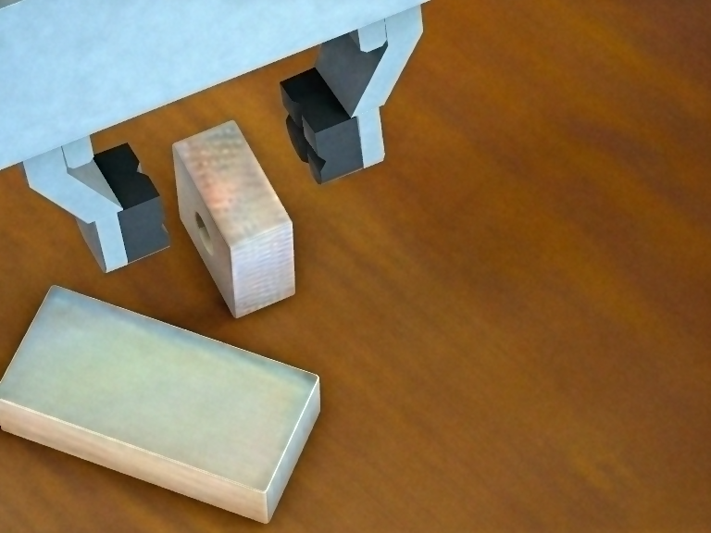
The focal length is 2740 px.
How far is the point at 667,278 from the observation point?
0.590 metres

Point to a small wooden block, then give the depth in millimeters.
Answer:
[227, 167], 571 millimeters

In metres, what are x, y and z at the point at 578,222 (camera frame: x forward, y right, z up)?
(0.598, 0.049, 0.010)

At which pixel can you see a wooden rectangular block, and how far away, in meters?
(245, 424), 0.555 meters

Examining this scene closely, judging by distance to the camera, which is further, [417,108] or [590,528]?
[417,108]

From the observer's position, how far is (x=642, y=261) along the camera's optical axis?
0.593 m

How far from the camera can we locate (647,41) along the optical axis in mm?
624

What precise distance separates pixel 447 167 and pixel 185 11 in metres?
0.117

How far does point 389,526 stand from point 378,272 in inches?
2.40

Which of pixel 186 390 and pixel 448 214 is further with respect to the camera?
pixel 448 214

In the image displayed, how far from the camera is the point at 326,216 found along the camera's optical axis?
0.599m

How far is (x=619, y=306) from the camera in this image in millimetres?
587

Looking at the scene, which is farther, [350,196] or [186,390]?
[350,196]

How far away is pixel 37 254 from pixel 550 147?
0.116 m

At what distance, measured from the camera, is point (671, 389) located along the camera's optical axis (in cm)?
57.6

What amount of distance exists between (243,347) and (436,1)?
0.101 m

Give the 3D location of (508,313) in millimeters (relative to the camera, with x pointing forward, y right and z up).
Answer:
(586, 33, -10)

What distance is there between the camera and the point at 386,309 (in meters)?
0.587

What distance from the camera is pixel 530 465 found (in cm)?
56.7
